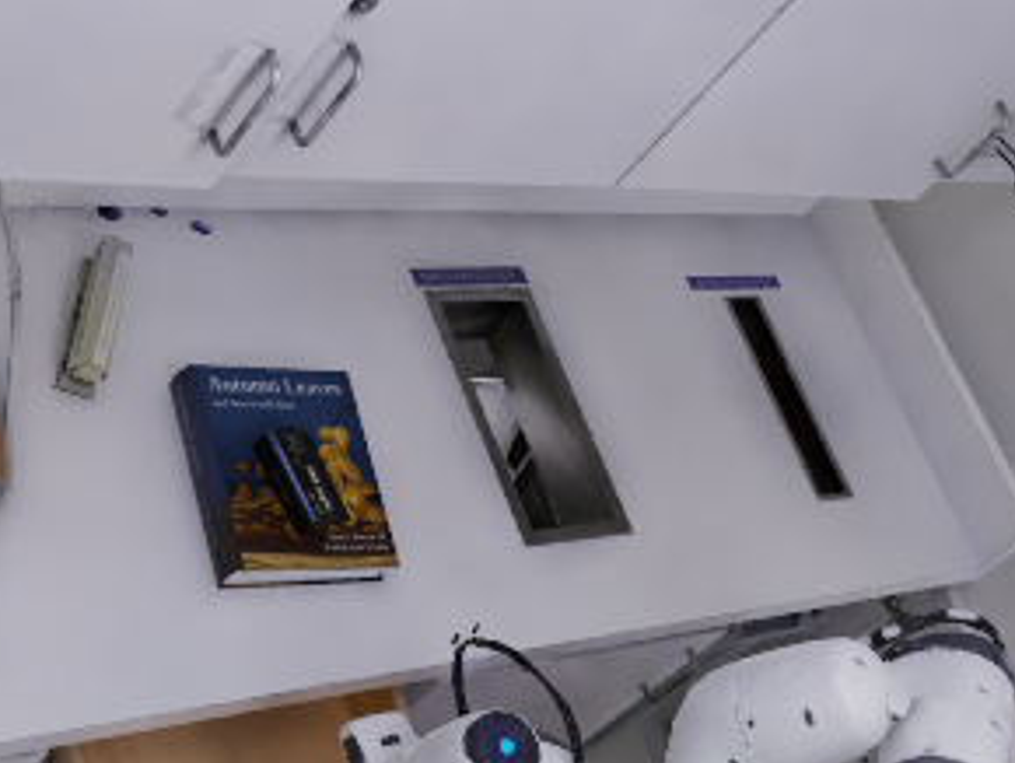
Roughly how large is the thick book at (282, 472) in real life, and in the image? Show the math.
Real span ~ 23.9 cm
Opposite edges: (256, 368), (310, 583)
Span in the image = sqrt((310 - 256)**2 + (583 - 368)**2) = 222 px
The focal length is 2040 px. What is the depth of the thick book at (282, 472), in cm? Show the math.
Depth = focal length * real span / span in the image = 2040 * 23.9 / 222 = 219.6 cm
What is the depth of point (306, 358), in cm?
227.9
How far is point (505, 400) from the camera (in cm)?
263.1
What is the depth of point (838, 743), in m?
1.655
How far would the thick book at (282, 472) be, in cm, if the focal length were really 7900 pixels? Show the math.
Depth = focal length * real span / span in the image = 7900 * 23.9 / 222 = 850.5 cm
